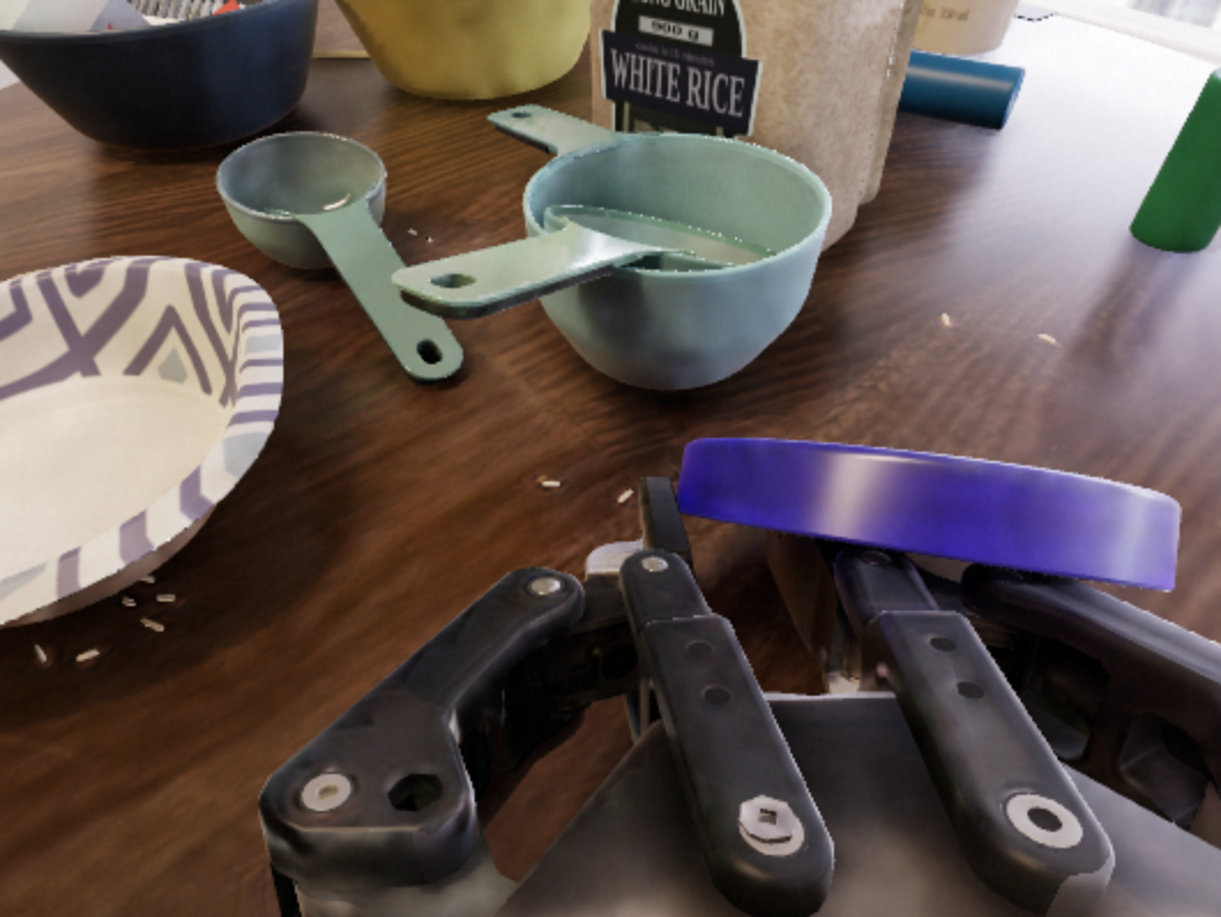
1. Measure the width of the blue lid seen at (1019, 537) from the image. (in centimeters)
The blue lid seen at (1019, 537) measures 1.6 centimetres across.
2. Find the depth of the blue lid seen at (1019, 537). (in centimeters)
From where the picture was taken, the blue lid seen at (1019, 537) is about 11.4 centimetres away.
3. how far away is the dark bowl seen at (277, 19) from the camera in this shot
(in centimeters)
The dark bowl seen at (277, 19) sits 36.7 centimetres from the camera.
